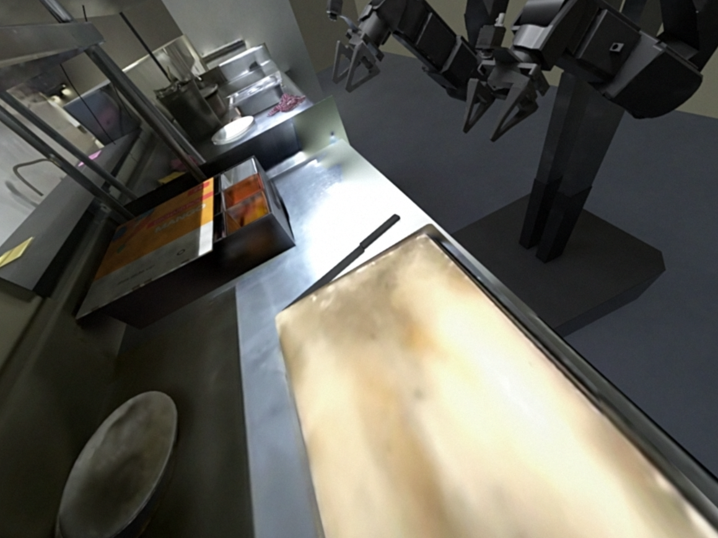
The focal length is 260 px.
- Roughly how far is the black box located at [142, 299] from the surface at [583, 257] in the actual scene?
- 146.2 cm
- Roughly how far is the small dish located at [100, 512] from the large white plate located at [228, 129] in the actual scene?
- 142.8 cm
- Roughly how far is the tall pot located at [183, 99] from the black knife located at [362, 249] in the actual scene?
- 137.4 cm
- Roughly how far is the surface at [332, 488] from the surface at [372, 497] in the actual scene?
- 4.4 cm
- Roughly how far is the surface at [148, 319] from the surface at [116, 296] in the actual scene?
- 9.5 cm
